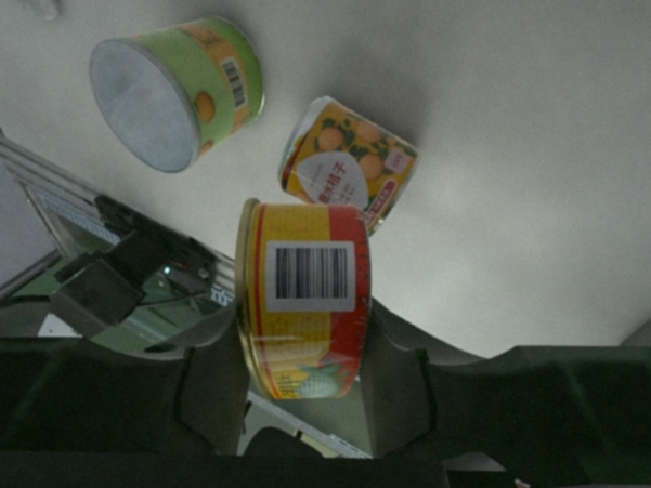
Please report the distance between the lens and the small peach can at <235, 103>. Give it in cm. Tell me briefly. About 20.9 cm from the camera.
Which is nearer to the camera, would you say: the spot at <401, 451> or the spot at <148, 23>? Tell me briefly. The spot at <401, 451> is the nearer one.
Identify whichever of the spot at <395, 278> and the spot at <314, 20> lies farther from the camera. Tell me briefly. Looks like the spot at <395, 278>.
